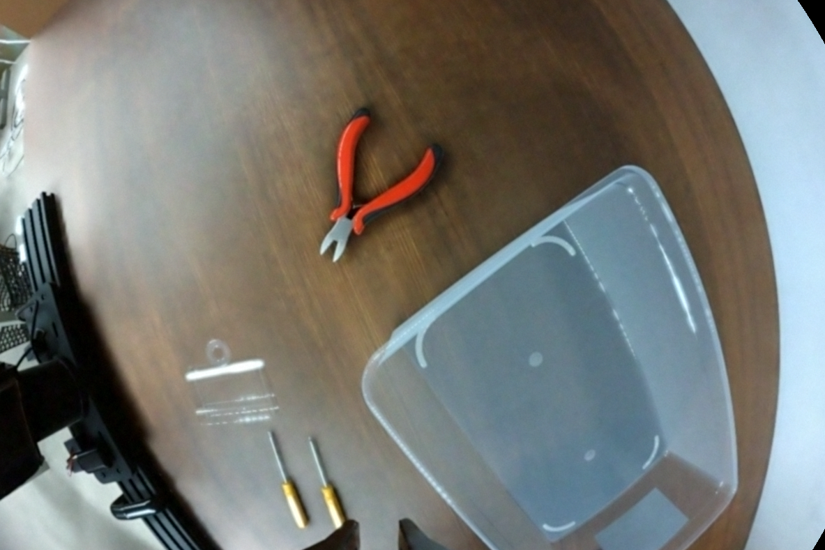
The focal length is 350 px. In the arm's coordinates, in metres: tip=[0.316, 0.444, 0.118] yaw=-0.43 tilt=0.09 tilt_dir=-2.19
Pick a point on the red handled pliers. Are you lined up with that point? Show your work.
Red handled pliers: at (402, 196)
Spot straight below the gripper: (384, 419)
Error right in the image ≈ 0.013 m
Error up in the image ≈ 0.162 m
Image right, in the arm's axes = (cos(yaw), sin(yaw)) = (cos(-0.43), sin(-0.43)) = (0.909, -0.417)
Image up, in the arm's axes = (-sin(yaw), cos(yaw)) = (0.417, 0.909)
Move = error right × image right + error up × image up = 0.013 × (0.909, -0.417) + 0.162 × (0.417, 0.909) = (0.079, 0.142) m
Goal = tip + move = (0.316, 0.444) + (0.079, 0.142) = (0.395, 0.586) m
Length of the move = √(0.079² + 0.142²) = 0.162 m
Lined up (within 0.02 m)? 0.162 ≥ 0.02, so no
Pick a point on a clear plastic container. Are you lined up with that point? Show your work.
Clear plastic container: at (563, 428)
Spot straight below the gripper: (384, 419)
Error right in the image ≈ 0.149 m
Error up in the image ≈ -0.018 m
Image right, in the arm's axes = (cos(yaw), sin(yaw)) = (cos(-0.43), sin(-0.43)) = (0.909, -0.417)
Image up, in the arm's axes = (-sin(yaw), cos(yaw)) = (0.417, 0.909)
Move = error right × image right + error up × image up = 0.149 × (0.909, -0.417) + (-0.018) × (0.417, 0.909) = (0.128, -0.078) m
Goal = tip + move = (0.316, 0.444) + (0.128, -0.078) = (0.444, 0.366) m
Length of the move = √(0.128² + (-0.078)²) = 0.150 m
Lined up (within 0.02 m)? 0.150 ≥ 0.02, so no
